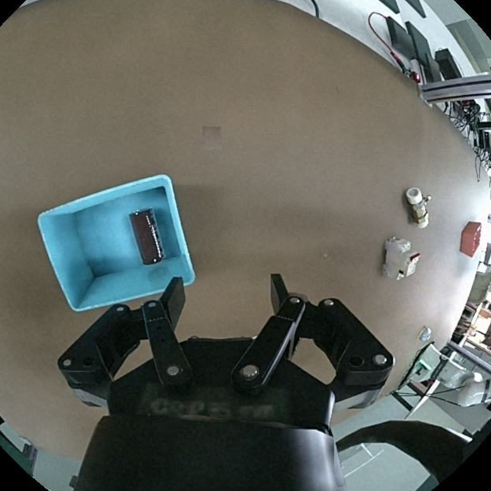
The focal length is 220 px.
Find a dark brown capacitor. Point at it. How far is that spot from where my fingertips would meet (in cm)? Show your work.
Where the fingertips would meet: pixel (228, 285), depth ≈ 16.5 cm
Dark brown capacitor: pixel (143, 233), depth ≈ 22.0 cm
Ahead = object depth - fingertip depth = 22.0 - 16.5 = 5.5 cm
Right of the fingertips ≈ -9.6 cm
Down from the fingertips ≈ -4.1 cm
Distance = √(ahead² + right² + down²) = √(5.5² + (-9.6)² + (-4.1)²) = 11.8 cm
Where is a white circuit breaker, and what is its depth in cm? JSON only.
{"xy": [401, 262], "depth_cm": 34.7}
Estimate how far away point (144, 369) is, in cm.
6.9
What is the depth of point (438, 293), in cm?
58.0
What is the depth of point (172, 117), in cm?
22.8
